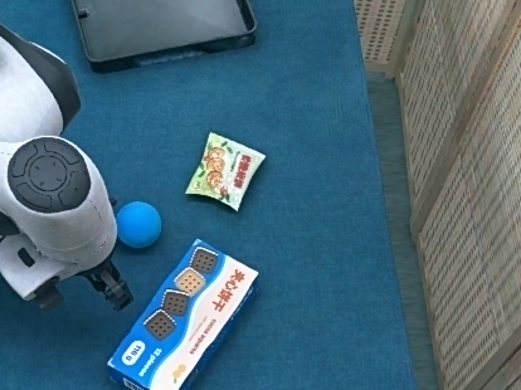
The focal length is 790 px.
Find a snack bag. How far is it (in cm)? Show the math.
Location: (222, 165)
Edges: (200, 163), (249, 183)
Span in pixels = √((249 − 200)² + (183 − 163)²) = 53 px
Physical span ≈ 7.7 cm
Distance = focal length × physical span / span in pixels = 790 × 7.7 / 53 = 114.8 cm
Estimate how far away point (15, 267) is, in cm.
81.7
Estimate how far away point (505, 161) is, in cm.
138.8
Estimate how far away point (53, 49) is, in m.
1.28
